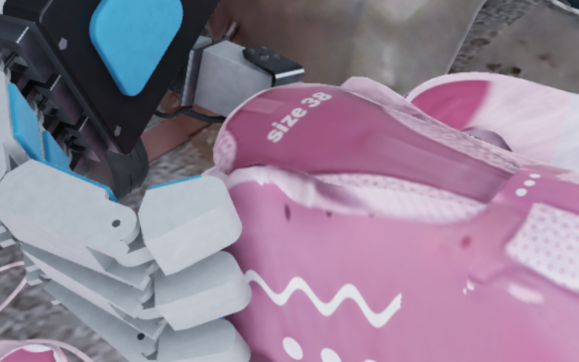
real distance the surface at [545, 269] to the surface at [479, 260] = 2.2 centimeters
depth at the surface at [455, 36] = 96.3 centimeters
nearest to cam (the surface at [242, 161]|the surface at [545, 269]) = the surface at [545, 269]
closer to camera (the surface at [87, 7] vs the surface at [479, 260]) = the surface at [479, 260]
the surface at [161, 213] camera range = 27.9 centimeters
